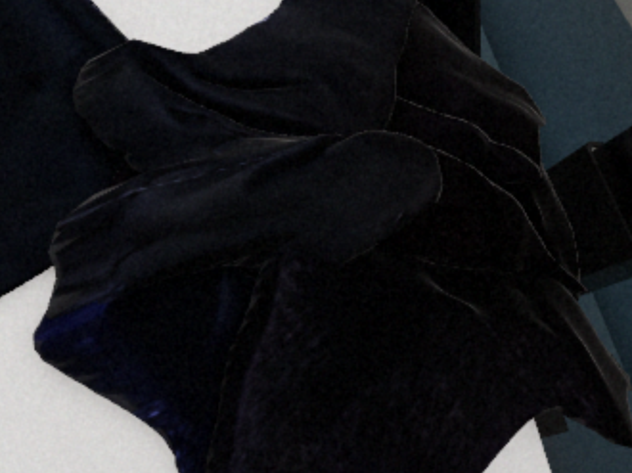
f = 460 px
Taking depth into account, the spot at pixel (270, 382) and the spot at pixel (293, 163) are 132 mm apart.
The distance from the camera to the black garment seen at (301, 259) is 292 mm.
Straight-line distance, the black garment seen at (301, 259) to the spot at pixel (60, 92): 242 mm.
